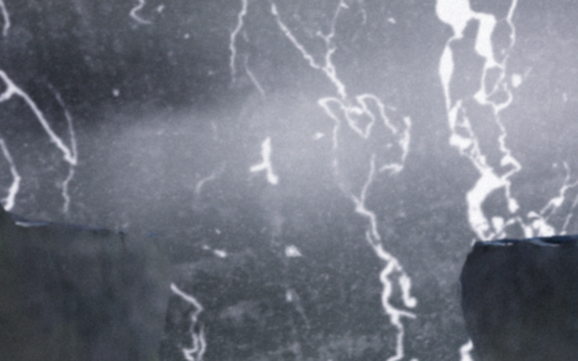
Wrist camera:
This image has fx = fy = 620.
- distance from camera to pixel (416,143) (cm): 21.9
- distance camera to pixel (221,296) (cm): 22.1
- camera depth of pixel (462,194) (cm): 22.9
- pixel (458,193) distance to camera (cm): 22.8
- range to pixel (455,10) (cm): 20.7
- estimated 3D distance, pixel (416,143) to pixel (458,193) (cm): 2.6
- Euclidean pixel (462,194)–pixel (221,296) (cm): 9.5
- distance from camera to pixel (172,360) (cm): 22.4
